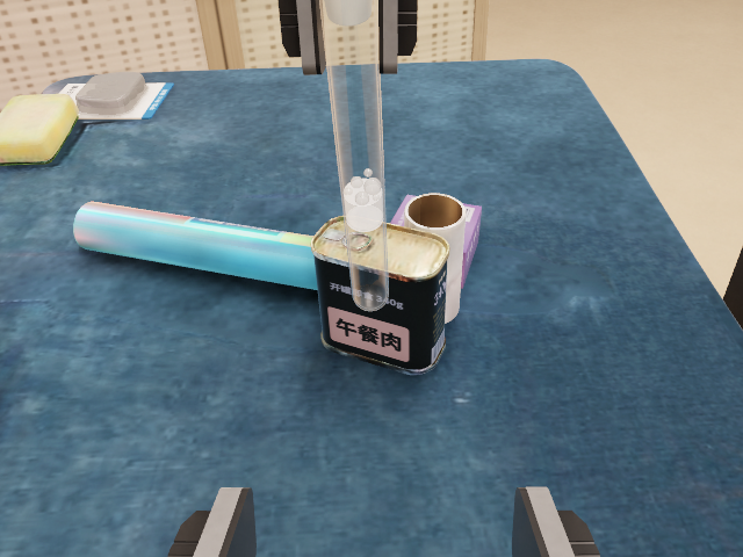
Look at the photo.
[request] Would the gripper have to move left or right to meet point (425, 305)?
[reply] Right.
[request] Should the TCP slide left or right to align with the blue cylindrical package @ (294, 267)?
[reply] Left.
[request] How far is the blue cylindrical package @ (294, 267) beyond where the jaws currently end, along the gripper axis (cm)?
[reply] 40.3 cm.
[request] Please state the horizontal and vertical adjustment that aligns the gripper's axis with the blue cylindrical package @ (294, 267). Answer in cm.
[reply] Left 7.4 cm, down 6.1 cm.
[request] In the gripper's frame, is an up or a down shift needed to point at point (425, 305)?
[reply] Down.
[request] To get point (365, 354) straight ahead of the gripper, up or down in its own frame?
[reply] Down.
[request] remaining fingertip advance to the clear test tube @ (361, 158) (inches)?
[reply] 6.2 in.
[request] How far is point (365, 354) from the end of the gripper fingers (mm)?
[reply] 356 mm.
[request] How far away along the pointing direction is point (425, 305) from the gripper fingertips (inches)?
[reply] 12.0 in.
